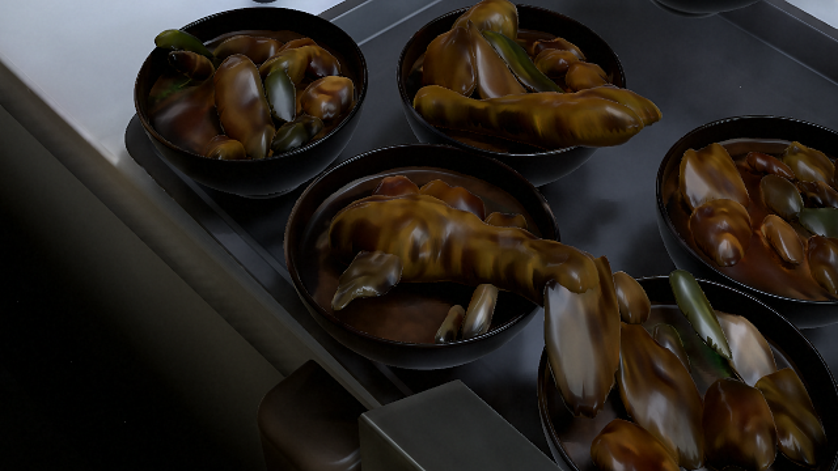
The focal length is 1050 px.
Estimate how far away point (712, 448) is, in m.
0.364
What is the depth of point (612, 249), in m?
0.485
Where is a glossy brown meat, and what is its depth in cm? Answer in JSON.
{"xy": [513, 122], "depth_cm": 45.6}
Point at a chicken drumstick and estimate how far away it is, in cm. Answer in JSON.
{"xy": [508, 253], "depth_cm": 39.4}
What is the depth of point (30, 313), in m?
0.992
